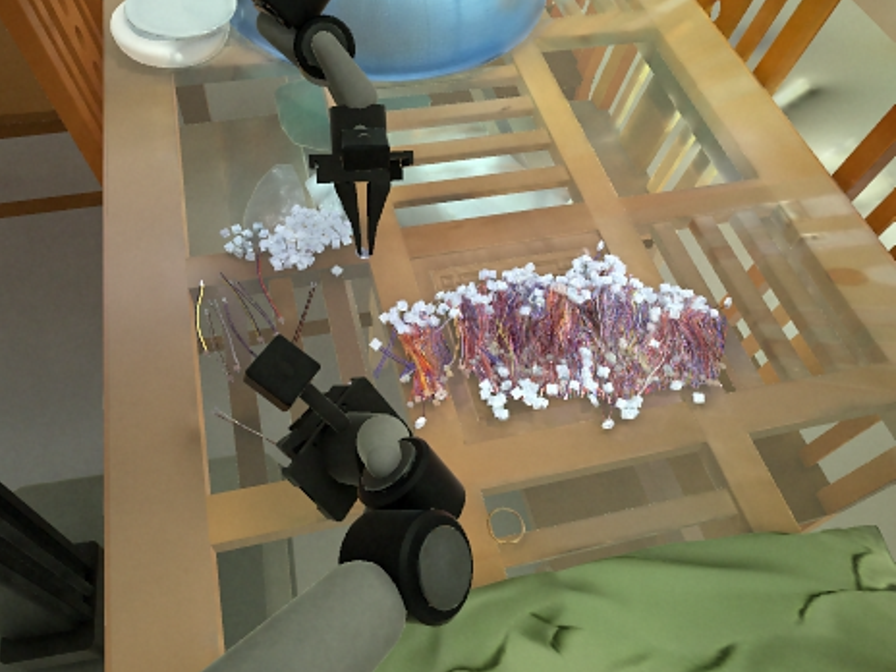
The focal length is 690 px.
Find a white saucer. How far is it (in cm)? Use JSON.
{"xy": [188, 6], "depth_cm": 94.8}
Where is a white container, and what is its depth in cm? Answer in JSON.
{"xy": [180, 53], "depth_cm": 90.7}
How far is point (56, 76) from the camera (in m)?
0.817
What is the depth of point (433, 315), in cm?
72.0
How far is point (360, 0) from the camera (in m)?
0.889
